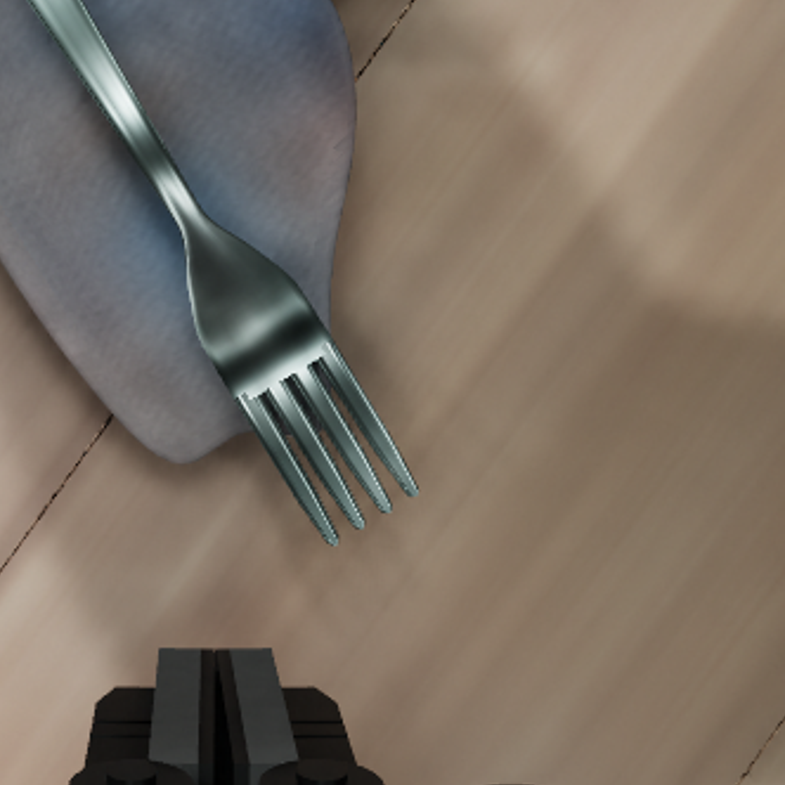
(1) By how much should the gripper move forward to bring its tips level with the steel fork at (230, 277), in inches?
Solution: 6.7 inches
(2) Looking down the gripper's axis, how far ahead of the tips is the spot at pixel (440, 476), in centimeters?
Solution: 17.6 centimeters
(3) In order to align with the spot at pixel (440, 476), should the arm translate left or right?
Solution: Right
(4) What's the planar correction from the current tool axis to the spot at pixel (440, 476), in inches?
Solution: 2.2 inches to the right, then 0.5 inches down
